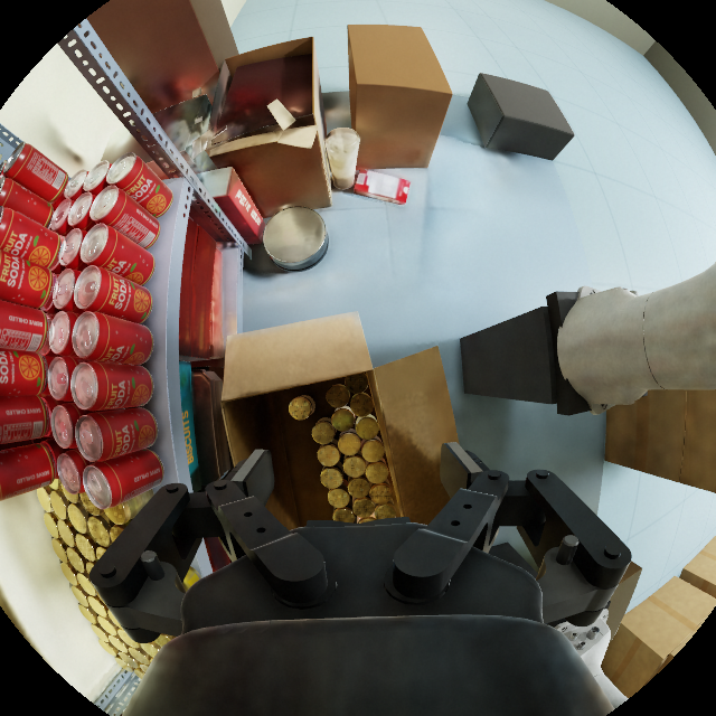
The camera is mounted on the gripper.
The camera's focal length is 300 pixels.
Query: What distance separates the dark crate @ <502, 114> from the camera?
Result: 0.615 meters
Query: what is distance of the point at <308, 38> to the camera
Result: 0.434 meters
Query: If I'm looking through this camera, how far away is the brown carton @ <264, 159>?
Result: 0.514 meters
